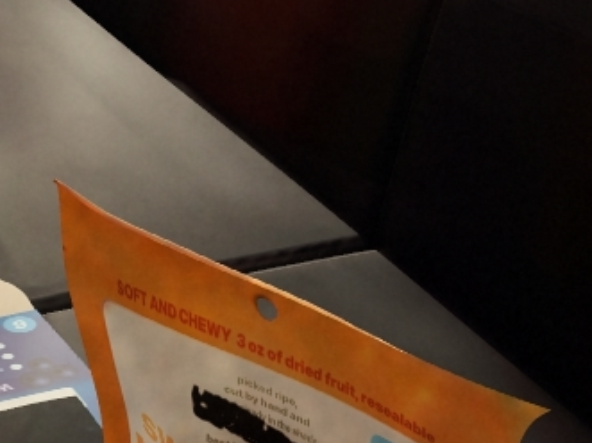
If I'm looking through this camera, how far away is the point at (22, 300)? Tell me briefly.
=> About 2.3 feet from the camera.
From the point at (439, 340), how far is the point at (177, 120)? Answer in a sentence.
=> It comes to 2.0 feet.
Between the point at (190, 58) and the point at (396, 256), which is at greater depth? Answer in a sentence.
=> The farther one is the point at (190, 58).
